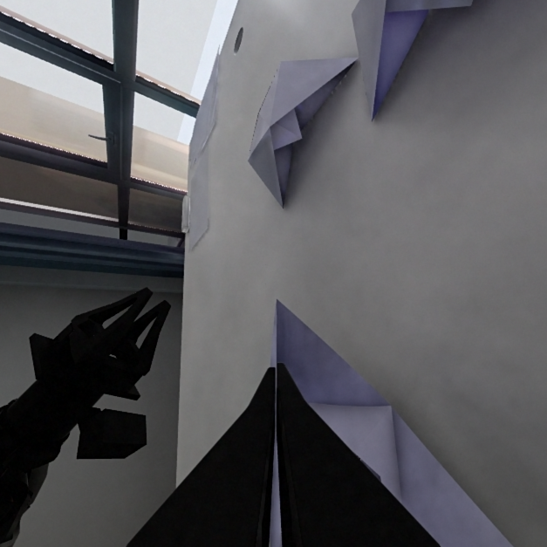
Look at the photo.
<question>How much distance separates the camera from the single paper sheet at 197,187?
A) 765mm B) 1265mm C) 2094mm</question>
<answer>A</answer>
<question>i need the depth for the paper boat at 280,115
A) 123mm B) 66mm C) 229mm</question>
<answer>C</answer>
<question>Need depth of pixel 386,33 from the camera.
A) 178mm B) 266mm</question>
<answer>A</answer>
<question>How far does the camera sit from pixel 91,428?
A) 178mm B) 384mm C) 83mm D) 38mm</question>
<answer>A</answer>
<question>Give me the range from the camera to pixel 17,413.
A) 102mm B) 25mm C) 207mm D) 51mm</question>
<answer>C</answer>
<question>I need to know which is nearer the camera, pixel 393,48 or pixel 277,425.
A) pixel 393,48 B) pixel 277,425</question>
<answer>B</answer>
